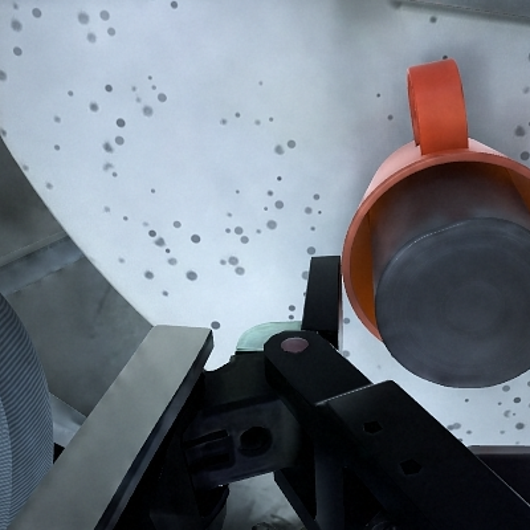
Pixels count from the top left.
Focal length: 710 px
Distance of the surface at (477, 183) from the gripper fingertips? Something like 2.1 centimeters.
Find the depth of the surface at (436, 151). About 17.1 centimeters.
Using the camera on the wrist, should the hand be nudged up or down to point right at the surface at (436, 151)? Nudge it up.
